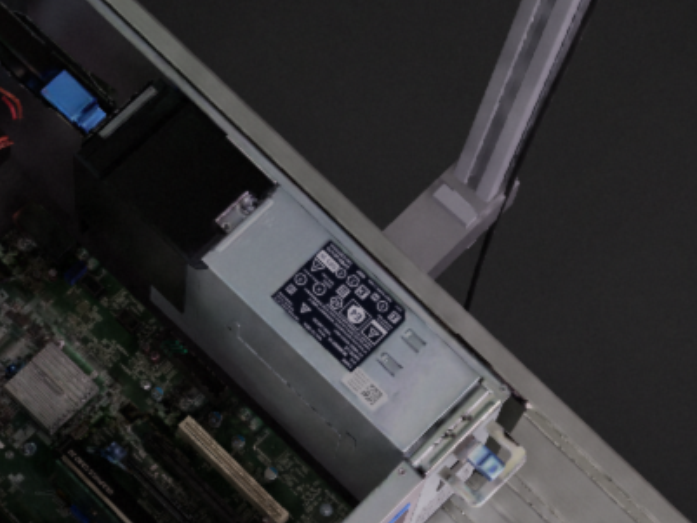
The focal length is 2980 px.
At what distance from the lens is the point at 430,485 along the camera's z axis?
1.70 metres

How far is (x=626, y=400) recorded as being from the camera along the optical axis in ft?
8.85

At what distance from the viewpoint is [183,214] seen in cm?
169.7

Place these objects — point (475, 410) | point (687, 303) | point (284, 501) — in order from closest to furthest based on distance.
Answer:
point (475, 410) → point (284, 501) → point (687, 303)

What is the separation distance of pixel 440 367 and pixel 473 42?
1.16m

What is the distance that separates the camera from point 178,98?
1.72m

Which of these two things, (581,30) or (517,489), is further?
(517,489)

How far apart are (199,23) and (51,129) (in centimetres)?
105.5

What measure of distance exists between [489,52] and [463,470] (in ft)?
3.56

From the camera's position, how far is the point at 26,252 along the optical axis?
6.030ft

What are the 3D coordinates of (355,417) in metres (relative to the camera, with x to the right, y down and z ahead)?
(0.004, 0.088, 1.683)

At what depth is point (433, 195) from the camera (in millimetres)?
1929

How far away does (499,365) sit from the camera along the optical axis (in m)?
1.86

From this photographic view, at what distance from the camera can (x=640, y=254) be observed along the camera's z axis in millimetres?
2746

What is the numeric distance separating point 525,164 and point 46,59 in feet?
3.58

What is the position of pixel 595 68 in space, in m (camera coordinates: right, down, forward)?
(0.233, -0.182, 2.803)

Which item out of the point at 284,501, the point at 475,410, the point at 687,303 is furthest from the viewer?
the point at 687,303

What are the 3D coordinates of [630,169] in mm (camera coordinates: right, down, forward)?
(262, -86, 2773)

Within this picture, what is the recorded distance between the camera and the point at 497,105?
1814 mm

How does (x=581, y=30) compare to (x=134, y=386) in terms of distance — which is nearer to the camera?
(x=581, y=30)

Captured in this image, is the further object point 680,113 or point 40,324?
point 680,113

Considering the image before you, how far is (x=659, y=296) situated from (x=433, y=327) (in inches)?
42.41

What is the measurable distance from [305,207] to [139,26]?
0.884 feet
